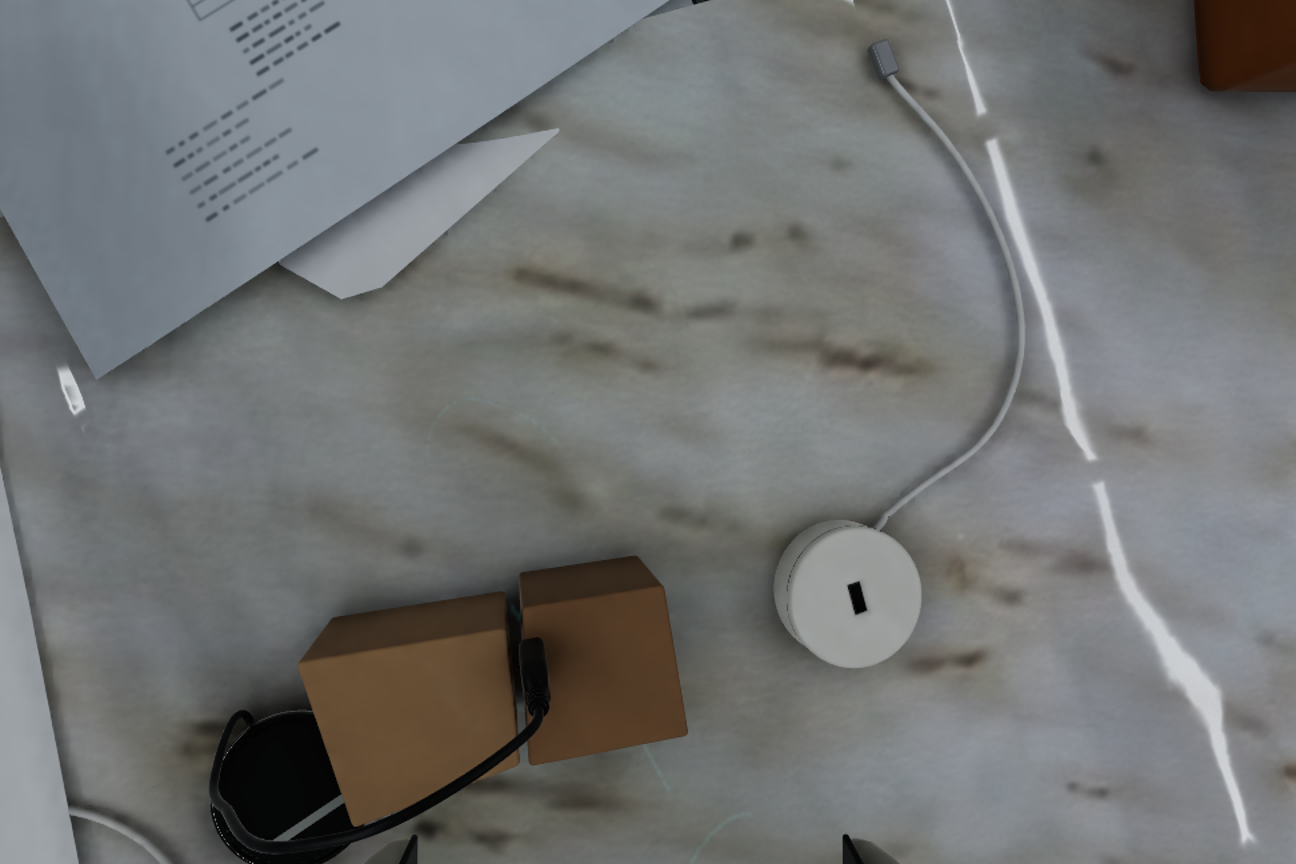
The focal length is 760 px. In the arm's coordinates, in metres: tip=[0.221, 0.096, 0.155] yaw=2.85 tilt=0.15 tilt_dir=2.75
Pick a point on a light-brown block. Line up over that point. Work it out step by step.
Light-brown block: pixel (591, 623)
Spot straight below the gripper: (589, 697)
Offset right in the picture ≈ 0.001 m
Offset up in the picture ≈ 0.027 m
Picture right, in the arm's axes = (cos(yaw), sin(yaw)) = (cos(2.85), sin(2.85)) = (-0.958, 0.287)
Picture up, in the arm's axes = (-sin(yaw), cos(yaw)) = (-0.287, -0.958)
Move = offset right × picture right + offset up × picture up = 0.001 × (-0.958, 0.287) + 0.027 × (-0.287, -0.958) = (-0.009, -0.026) m
Goal = tip + move = (0.221, 0.096) + (-0.009, -0.026) = (0.212, 0.070) m
Length of the move = √((-0.009)² + (-0.026)²) = 0.028 m
Lined up before moving (within 0.02 m)? 0.028 ≥ 0.02, so no
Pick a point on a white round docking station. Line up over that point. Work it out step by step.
White round docking station: pixel (831, 602)
Spot straight below the gripper: (589, 697)
Offset right in the picture ≈ 0.107 m
Offset up in the picture ≈ 0.021 m
Picture right, in the arm's axes = (cos(yaw), sin(yaw)) = (cos(2.85), sin(2.85)) = (-0.958, 0.287)
Picture up, in the arm's axes = (-sin(yaw), cos(yaw)) = (-0.287, -0.958)
Move = offset right × picture right + offset up × picture up = 0.107 × (-0.958, 0.287) + 0.021 × (-0.287, -0.958) = (-0.109, 0.011) m
Goal = tip + move = (0.221, 0.096) + (-0.109, 0.011) = (0.112, 0.107) m
Length of the move = √((-0.109)² + 0.011²) = 0.110 m
Lined up before moving (within 0.02 m)? 0.110 ≥ 0.02, so no
